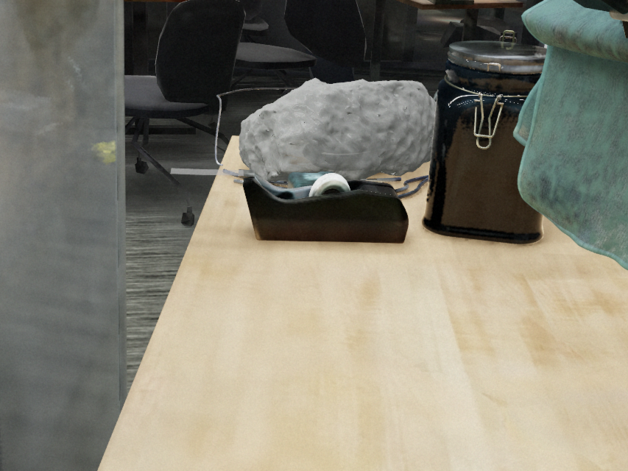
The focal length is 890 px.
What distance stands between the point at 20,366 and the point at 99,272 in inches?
12.89

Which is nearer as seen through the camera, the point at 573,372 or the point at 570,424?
the point at 570,424

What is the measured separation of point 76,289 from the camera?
40.76 inches

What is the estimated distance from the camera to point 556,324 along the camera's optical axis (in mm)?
718

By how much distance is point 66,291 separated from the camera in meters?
0.988

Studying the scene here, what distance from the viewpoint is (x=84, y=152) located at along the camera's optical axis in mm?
1027

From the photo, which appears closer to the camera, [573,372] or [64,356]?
[573,372]

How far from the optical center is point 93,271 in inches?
44.07

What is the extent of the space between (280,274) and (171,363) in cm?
17.7

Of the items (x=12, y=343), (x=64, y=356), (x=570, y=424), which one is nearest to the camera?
(x=570, y=424)

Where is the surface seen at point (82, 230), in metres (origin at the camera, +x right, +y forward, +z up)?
(-0.272, 1.041, 0.006)

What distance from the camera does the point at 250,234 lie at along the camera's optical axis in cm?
86.1

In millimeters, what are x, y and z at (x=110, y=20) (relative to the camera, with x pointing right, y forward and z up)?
(-256, 1116, 270)

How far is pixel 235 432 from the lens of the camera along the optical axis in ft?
1.805

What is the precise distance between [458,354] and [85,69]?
1.877 feet

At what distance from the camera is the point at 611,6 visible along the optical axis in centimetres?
46.2

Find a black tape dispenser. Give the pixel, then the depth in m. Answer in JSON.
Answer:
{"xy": [375, 207], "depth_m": 0.843}

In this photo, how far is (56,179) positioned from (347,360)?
423 millimetres
